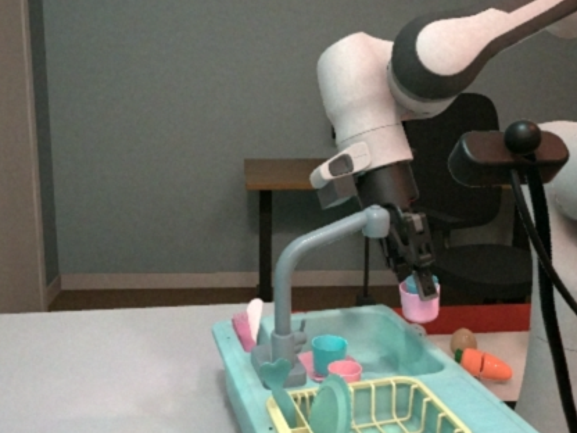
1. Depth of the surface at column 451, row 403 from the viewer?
Approx. 68.3 centimeters.
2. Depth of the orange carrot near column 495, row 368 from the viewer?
Approx. 94.8 centimeters.
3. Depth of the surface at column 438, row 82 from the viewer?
Approx. 69.6 centimeters.
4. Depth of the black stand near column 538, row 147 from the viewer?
Approx. 38.9 centimeters.
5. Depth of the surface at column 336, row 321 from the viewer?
Approx. 93.3 centimeters.
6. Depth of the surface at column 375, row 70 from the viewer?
Approx. 78.6 centimeters.
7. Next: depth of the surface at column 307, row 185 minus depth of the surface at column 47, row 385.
Approx. 175.2 centimeters.
